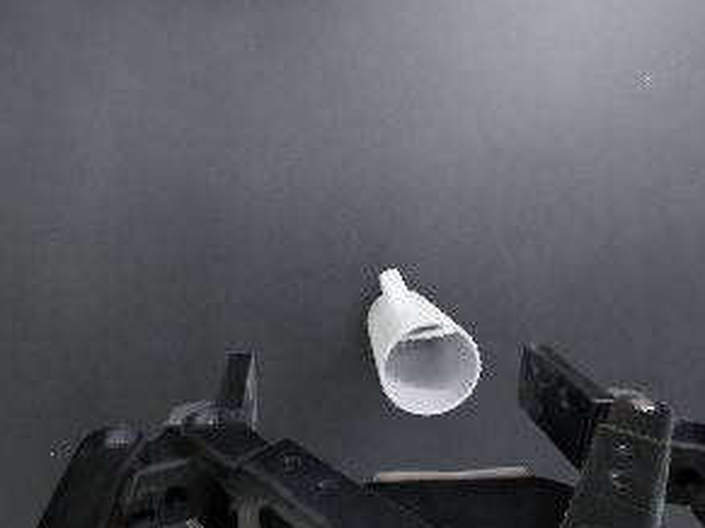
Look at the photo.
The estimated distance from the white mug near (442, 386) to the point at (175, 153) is 339 mm.
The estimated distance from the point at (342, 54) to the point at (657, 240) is 382 mm.
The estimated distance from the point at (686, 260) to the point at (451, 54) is 336 mm.
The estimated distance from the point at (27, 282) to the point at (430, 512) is 535 mm.
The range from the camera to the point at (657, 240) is 555 mm.
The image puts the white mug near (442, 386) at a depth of 456 mm.
